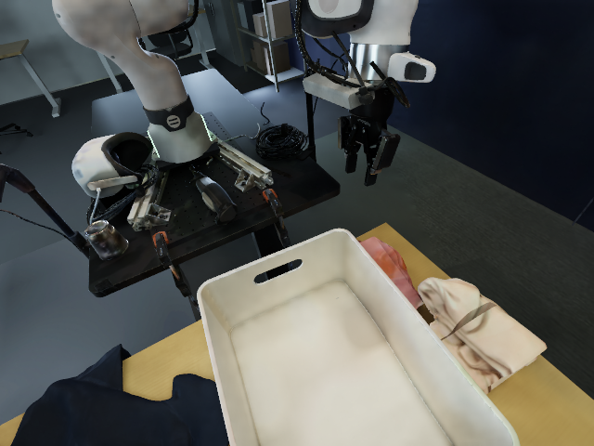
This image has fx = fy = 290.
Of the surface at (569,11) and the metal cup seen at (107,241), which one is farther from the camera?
The surface at (569,11)
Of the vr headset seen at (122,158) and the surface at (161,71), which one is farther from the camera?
The vr headset seen at (122,158)
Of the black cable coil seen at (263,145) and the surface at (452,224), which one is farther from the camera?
The surface at (452,224)
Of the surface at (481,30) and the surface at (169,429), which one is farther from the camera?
The surface at (481,30)
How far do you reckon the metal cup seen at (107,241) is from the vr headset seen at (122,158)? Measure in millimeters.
276 millimetres
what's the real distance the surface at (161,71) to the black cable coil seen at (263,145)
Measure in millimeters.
321 millimetres
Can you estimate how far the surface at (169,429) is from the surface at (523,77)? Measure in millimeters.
2149 millimetres
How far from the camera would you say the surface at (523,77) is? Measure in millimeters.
1601 millimetres
